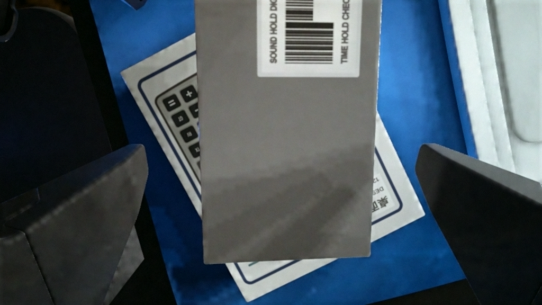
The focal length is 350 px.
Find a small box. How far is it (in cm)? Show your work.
Position in the image: (285, 70)
Endpoints: (199, 132), (375, 132)
Size in the image = 375 - 199 = 176 px
True size ≈ 6.1 cm
Depth = focal length × true size / size in the image = 350 × 6.1 / 176 = 12.1 cm
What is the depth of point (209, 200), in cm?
12.2
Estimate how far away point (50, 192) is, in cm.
7.2
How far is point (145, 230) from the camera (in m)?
0.277
